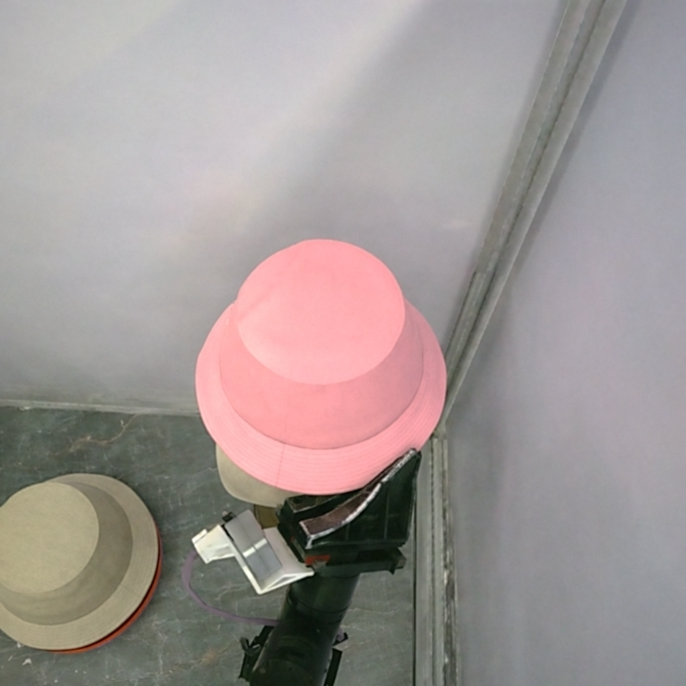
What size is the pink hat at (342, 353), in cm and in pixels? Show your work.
Actual size ≈ 21.0 cm
Edge pixels: (218, 444), (411, 304)
Apparent size = sqrt((411 - 218)^2 + (444 - 304)^2) = 238 px
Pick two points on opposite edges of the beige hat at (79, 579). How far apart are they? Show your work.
Actual size ≈ 22.1 cm
Edge pixels: (79, 473), (79, 646)
Apparent size = 646 - 473 = 173 px
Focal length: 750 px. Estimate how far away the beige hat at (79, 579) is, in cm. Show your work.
Depth = focal length * actual size / apparent size = 750 * 22.1 / 173 = 95.8 cm
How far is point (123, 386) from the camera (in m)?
1.185
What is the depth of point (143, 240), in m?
0.829
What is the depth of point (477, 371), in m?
0.991
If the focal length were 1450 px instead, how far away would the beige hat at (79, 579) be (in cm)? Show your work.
Depth = focal length * actual size / apparent size = 1450 * 22.1 / 173 = 185.2 cm
